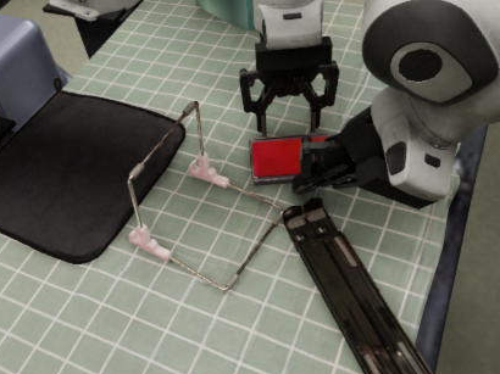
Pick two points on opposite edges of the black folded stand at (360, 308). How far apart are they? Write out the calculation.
Physical size ≈ 6.1 cm
Edge pixels: (336, 324), (382, 295)
Size in pixels = √((382 - 336)² + (324 - 295)²) = 54 px
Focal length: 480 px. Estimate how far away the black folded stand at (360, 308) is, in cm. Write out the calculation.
Distance = focal length × physical size / size in pixels = 480 × 6.1 / 54 = 54.2 cm
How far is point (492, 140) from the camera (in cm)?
160.5
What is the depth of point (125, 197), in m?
0.714
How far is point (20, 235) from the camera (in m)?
0.702
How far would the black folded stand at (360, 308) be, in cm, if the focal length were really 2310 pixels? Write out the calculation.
Distance = focal length × physical size / size in pixels = 2310 × 6.1 / 54 = 260.9 cm
